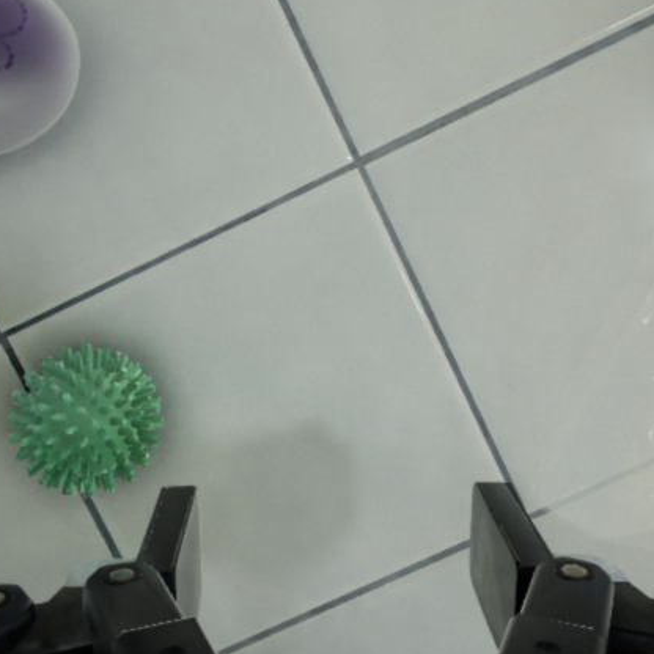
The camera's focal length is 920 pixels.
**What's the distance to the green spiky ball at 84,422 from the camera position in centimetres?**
23 cm

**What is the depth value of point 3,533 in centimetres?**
27 cm

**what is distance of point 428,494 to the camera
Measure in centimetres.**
27 cm

